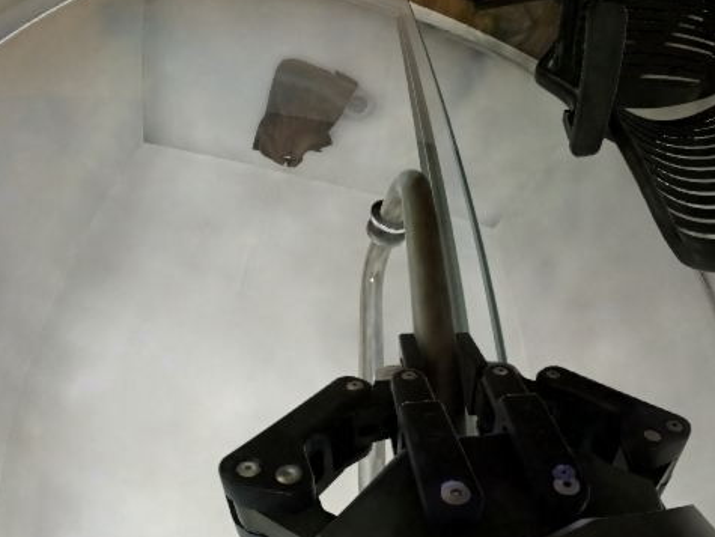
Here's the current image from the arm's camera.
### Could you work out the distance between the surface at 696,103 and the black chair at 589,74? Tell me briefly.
Looks like 713 mm.

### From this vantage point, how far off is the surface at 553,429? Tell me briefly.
The surface at 553,429 sits about 81 mm away.

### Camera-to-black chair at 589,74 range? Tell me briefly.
I'd say 362 mm.

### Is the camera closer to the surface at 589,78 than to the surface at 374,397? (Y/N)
N

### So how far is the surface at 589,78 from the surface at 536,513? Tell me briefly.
Approximately 488 mm.

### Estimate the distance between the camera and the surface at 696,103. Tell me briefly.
The depth is 650 mm.

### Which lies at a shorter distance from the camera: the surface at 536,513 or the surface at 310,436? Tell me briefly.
The surface at 536,513.

